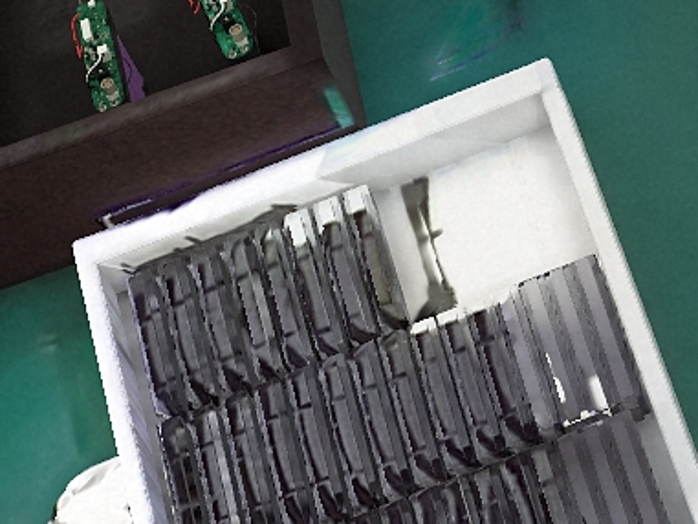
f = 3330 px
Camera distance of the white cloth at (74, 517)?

7.3 ft

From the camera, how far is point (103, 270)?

7.6 ft

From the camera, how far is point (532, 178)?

7.5 ft

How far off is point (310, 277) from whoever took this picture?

7.4 ft

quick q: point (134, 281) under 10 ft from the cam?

yes

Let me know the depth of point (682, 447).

6.7 ft

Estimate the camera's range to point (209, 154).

7.7 ft

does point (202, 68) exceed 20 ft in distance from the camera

no

